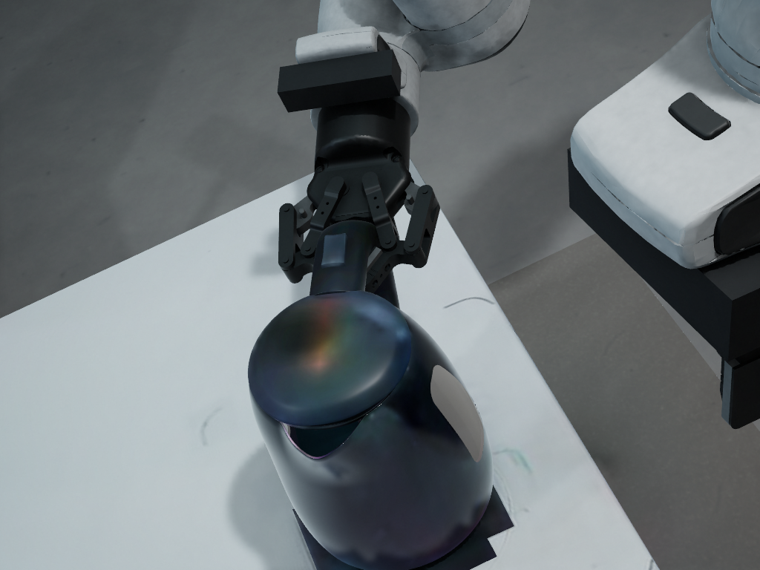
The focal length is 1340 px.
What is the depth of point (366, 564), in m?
1.017
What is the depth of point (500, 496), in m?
1.053
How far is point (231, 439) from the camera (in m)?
1.175
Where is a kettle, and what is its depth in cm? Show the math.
Pixel: (355, 420)
Endpoints: (270, 456), (447, 356)
Size in pixels = √((447 - 270)² + (456 - 356)²) = 203 px
True size ≈ 14.3 cm
Depth = focal length × true size / size in pixels = 1340 × 14.3 / 203 = 94.4 cm
